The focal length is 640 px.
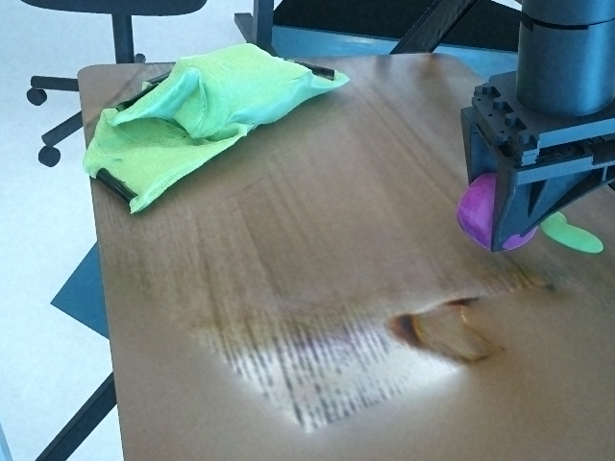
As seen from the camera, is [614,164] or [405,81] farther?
[405,81]

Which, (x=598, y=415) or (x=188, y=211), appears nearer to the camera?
(x=598, y=415)

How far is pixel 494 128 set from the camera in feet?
1.262

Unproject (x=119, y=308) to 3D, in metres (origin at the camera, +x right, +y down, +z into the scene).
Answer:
(-0.117, 0.049, 0.397)

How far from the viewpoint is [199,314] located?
400 millimetres

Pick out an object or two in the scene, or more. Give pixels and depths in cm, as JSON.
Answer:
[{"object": "green cloth", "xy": [175, 100], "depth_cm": 54.1}]

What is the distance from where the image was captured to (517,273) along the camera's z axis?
1.519 feet

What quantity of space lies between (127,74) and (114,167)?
184 millimetres

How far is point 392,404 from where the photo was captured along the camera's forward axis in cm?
36.1

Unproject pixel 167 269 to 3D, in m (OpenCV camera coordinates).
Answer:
(-0.094, 0.026, 0.430)

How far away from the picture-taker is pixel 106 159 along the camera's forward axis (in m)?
0.509

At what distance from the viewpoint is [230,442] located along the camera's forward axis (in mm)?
332

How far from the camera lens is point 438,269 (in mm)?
458

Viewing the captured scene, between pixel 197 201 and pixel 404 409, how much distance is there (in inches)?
9.03

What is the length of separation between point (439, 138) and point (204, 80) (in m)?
0.228

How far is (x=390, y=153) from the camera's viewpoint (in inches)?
22.79

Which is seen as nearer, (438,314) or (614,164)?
(614,164)

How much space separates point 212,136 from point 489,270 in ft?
0.838
